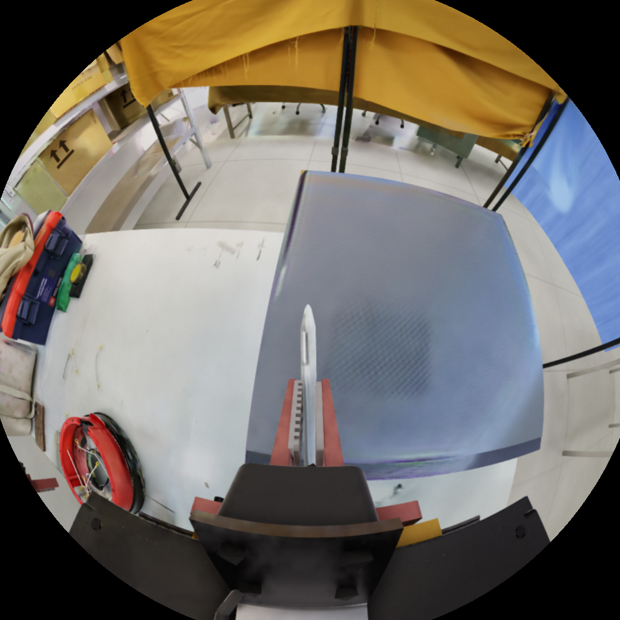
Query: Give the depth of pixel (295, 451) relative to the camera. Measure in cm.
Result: Depth: 7.5 centimetres.
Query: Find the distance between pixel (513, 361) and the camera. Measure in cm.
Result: Maybe 18.8 centimetres.
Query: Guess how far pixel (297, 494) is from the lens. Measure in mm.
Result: Approximately 27 millimetres.
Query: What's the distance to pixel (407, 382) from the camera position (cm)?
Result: Its depth is about 18.9 centimetres.
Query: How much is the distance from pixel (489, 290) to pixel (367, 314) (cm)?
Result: The distance is about 16.8 centimetres.
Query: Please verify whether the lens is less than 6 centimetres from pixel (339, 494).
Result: yes
